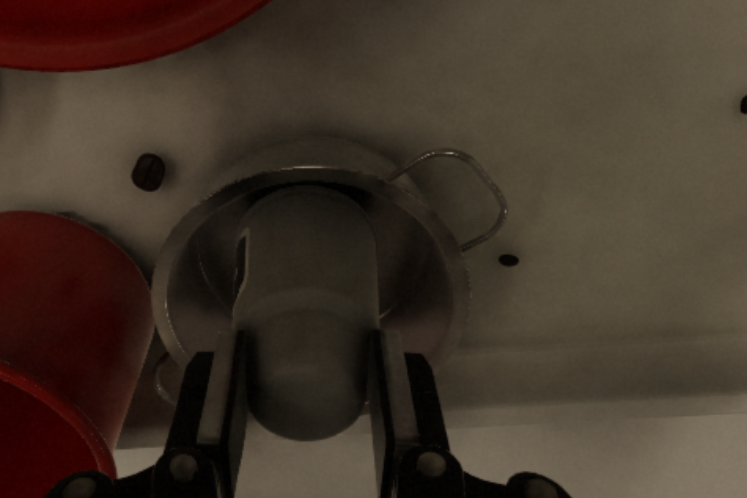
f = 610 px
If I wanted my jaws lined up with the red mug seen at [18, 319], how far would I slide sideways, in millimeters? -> 79 left
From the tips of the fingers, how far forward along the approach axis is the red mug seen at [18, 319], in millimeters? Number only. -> 12
